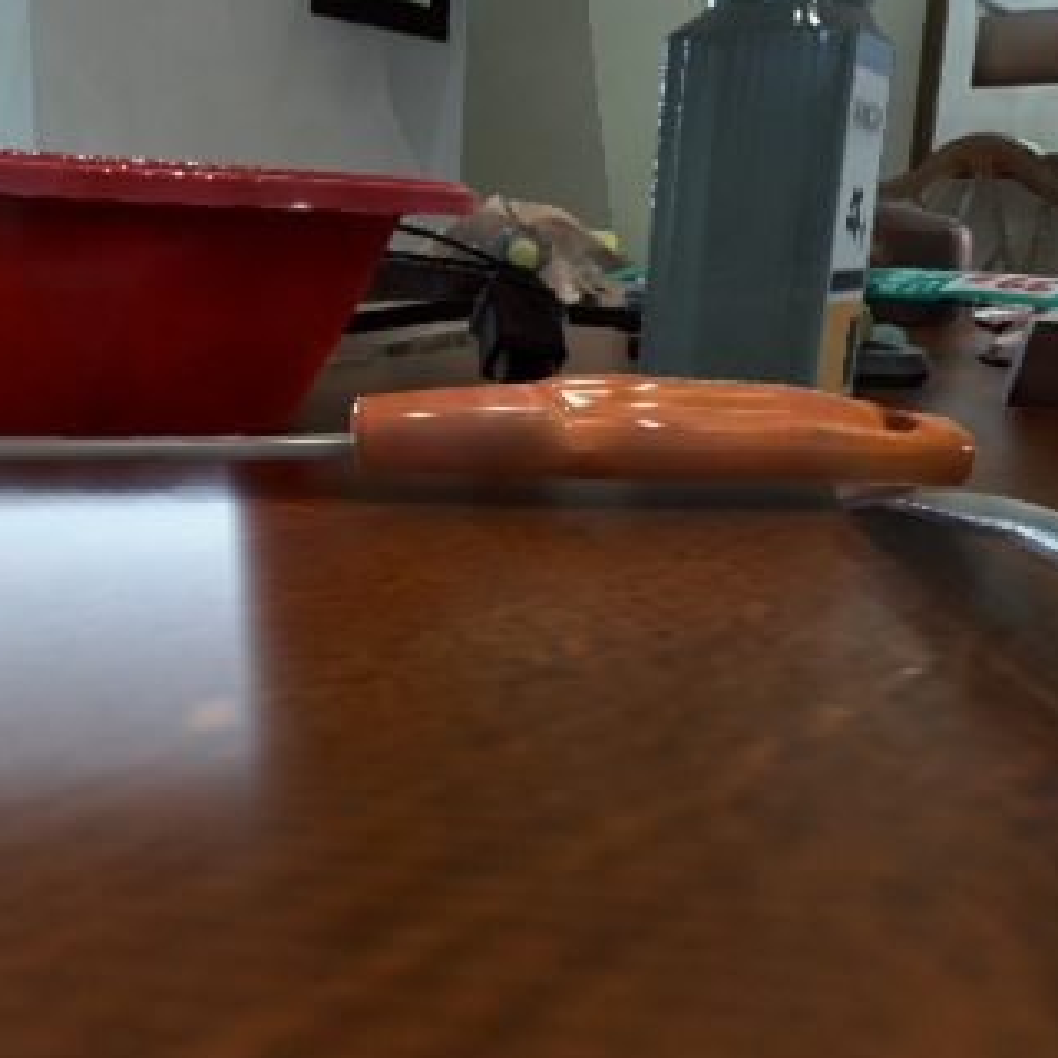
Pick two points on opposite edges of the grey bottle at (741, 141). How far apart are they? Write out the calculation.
Actual size ~ 5.2 cm
Edge pixels: (658, 133), (882, 156)
Size in the image = sqrt((882 - 658)**2 + (156 - 133)**2) = 225 px
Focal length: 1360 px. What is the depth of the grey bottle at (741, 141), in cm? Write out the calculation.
Depth = focal length * actual size / size in the image = 1360 * 5.2 / 225 = 31.4 cm
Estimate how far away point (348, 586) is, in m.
0.161
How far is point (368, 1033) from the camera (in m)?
0.074
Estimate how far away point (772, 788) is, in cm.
10.8
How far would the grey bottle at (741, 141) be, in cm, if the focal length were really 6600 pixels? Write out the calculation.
Depth = focal length * actual size / size in the image = 6600 * 5.2 / 225 = 152.5 cm
